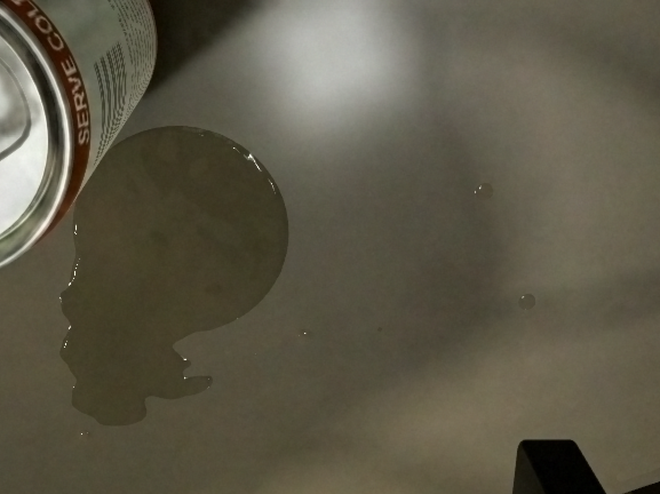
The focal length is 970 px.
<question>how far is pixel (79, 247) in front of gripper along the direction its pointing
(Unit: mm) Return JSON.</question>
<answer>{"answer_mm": 172}</answer>
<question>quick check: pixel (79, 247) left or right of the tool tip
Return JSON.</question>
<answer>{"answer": "left"}</answer>
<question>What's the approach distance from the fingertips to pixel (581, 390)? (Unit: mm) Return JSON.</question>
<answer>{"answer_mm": 173}</answer>
